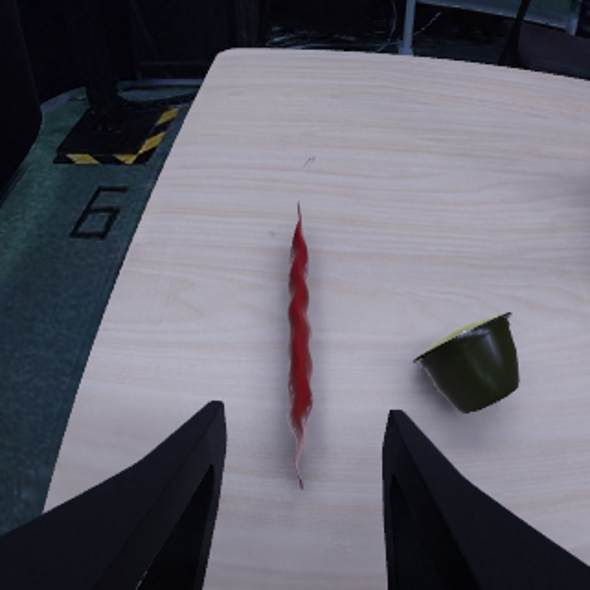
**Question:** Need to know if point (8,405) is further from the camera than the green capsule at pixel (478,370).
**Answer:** Yes

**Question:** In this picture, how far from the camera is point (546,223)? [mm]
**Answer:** 310 mm

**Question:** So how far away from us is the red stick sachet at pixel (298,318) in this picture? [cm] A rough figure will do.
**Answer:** 22 cm

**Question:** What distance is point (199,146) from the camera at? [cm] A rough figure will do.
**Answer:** 36 cm

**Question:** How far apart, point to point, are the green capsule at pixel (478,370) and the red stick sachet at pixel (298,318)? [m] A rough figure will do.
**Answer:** 0.09 m

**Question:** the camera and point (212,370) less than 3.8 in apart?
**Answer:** No

